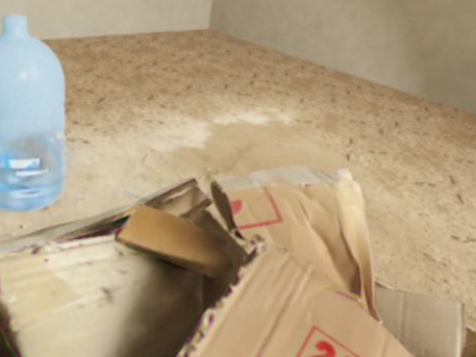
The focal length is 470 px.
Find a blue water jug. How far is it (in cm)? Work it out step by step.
Pixel: (22, 61)
Edge pixels: (16, 14), (16, 208)
Size in the image = 208 - 14 = 194 px
Actual size: about 47.2 cm
Distance = focal length * actual size / size in the image = 470 * 47.2 / 194 = 114.4 cm
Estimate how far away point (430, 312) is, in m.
0.393
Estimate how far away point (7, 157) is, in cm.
117.3
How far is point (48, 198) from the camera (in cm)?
128.6
